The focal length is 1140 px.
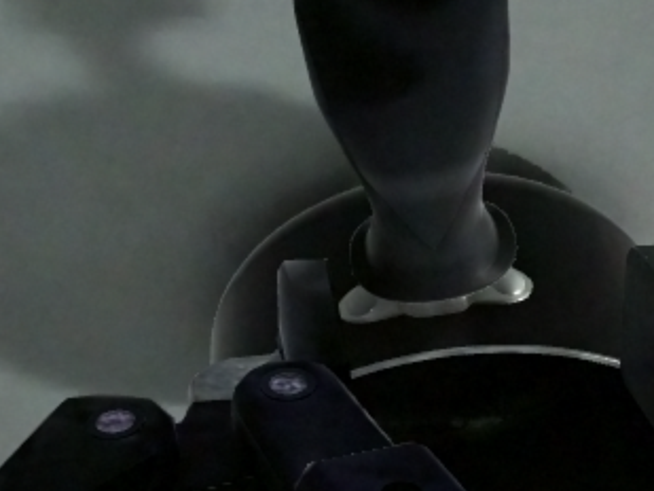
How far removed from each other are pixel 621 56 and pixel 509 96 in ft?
0.10

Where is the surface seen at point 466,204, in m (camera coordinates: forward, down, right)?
(0.228, -0.008, 0.028)

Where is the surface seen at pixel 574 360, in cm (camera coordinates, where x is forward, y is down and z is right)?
(40.7, 4.0, 8.7)

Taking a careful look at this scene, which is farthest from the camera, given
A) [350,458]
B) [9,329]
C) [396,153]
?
[9,329]

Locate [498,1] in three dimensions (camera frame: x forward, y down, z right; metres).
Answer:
(0.170, -0.036, 0.026)

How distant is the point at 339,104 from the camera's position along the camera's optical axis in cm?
18.5

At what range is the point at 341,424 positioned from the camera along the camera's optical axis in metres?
0.12

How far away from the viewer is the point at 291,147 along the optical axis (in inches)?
12.84

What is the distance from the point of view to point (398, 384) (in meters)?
0.41

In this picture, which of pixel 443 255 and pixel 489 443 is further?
pixel 489 443

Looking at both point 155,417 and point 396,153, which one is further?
point 396,153

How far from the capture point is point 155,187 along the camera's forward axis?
0.33 meters

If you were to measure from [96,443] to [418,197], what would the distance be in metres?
0.12

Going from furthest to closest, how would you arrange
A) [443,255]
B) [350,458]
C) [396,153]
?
[443,255]
[396,153]
[350,458]

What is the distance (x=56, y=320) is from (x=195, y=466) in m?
0.27

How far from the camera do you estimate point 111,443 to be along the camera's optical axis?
0.374 feet

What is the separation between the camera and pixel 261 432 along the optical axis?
116mm

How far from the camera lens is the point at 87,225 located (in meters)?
0.34

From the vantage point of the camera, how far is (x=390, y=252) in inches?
9.80

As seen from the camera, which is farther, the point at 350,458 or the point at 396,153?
the point at 396,153

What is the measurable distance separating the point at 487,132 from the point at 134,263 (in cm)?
18.5

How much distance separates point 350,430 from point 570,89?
22.2 cm
